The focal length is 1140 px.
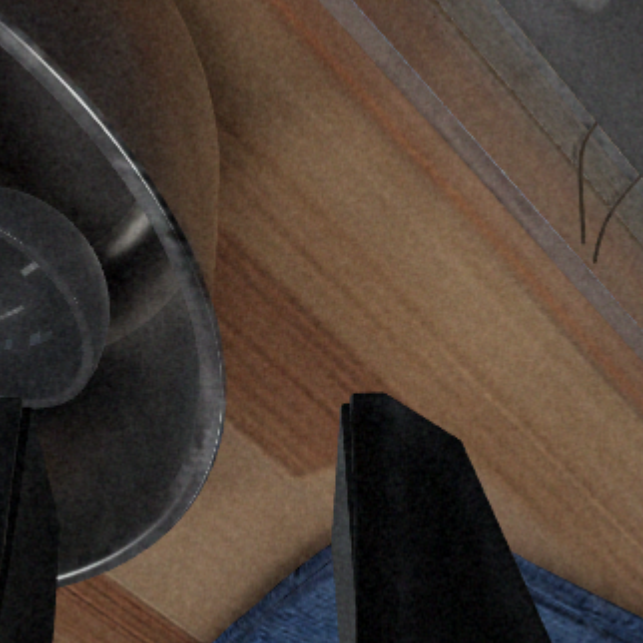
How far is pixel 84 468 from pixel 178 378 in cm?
2.3

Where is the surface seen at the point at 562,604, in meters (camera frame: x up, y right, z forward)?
(-0.053, 0.045, 0.221)

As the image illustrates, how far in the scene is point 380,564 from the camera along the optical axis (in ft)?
0.295

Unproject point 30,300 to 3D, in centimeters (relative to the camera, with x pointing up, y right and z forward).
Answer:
(0.3, -4.6, 17.9)

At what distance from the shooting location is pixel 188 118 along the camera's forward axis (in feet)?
0.417

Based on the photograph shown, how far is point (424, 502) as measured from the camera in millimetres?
94

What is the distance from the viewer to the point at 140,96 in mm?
114

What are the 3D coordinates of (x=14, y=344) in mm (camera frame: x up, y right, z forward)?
(-4, -48, 179)

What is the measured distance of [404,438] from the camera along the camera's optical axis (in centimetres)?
9.9

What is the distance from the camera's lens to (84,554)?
0.500 feet

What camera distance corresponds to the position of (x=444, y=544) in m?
0.091

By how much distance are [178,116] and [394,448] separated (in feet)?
0.154

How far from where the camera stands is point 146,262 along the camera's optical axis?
17.3 cm

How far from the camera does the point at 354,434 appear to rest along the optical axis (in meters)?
0.100
